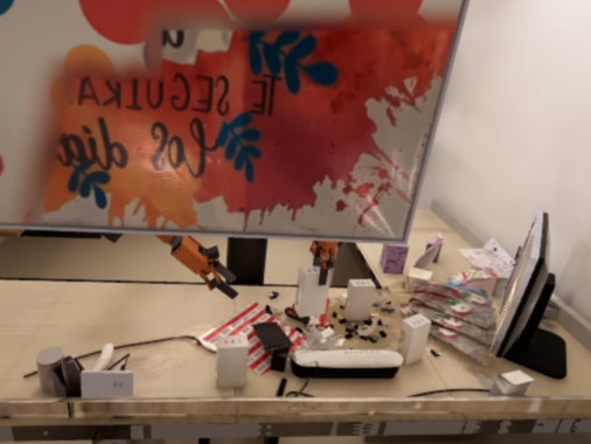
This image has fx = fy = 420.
Query: Between the clear plastic container at (386, 312) and the toy box at (308, 304), which is at greater depth?
Result: The clear plastic container.
Query: Which has the larger depth value, the surface at (471, 352) or the surface at (269, 443)?
Result: The surface at (269, 443).
Query: Depth of the surface at (571, 324) from the viewer, in centimetres? No need to be exact.
Result: 156 centimeters.
Query: How much distance lies between the surface at (333, 355) and the clear plastic container at (386, 312), point to point, in centimetres? No need to be exact.
Result: 37 centimeters.
